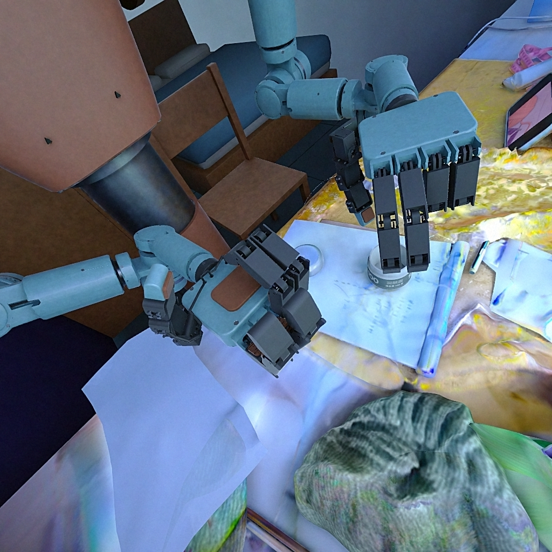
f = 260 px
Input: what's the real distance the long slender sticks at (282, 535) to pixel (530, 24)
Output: Approx. 125.9 cm
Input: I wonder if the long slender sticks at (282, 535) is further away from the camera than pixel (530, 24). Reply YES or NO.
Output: NO
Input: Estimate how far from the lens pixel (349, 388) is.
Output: Approx. 35.0 cm
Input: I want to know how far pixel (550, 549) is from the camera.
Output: Approx. 21.7 cm
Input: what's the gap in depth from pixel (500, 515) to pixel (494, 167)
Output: Approx. 26.2 cm
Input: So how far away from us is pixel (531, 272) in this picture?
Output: Approx. 35.8 cm
